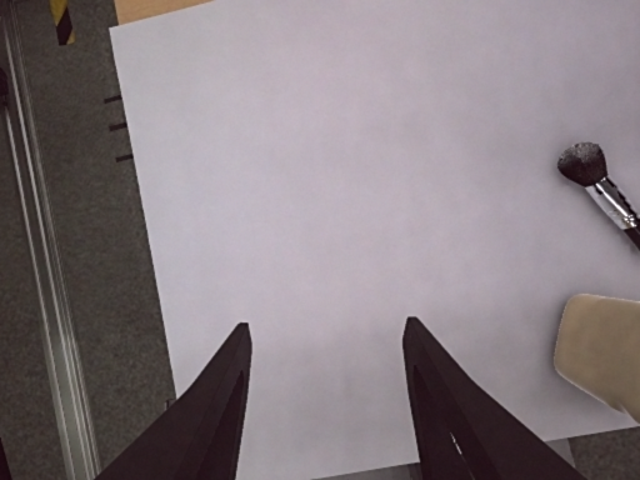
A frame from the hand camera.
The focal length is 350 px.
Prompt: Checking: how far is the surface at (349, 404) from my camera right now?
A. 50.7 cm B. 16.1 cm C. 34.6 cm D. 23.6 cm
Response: C. 34.6 cm

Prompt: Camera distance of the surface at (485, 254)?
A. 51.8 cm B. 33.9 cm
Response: B. 33.9 cm

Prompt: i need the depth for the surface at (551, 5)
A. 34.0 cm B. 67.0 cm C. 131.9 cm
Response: A. 34.0 cm

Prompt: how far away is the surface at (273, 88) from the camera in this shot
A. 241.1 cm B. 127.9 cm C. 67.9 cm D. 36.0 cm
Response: D. 36.0 cm

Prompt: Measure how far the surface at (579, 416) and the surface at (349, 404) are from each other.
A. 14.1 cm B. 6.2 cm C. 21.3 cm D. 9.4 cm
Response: C. 21.3 cm

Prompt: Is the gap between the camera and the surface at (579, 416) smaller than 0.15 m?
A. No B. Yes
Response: A. No

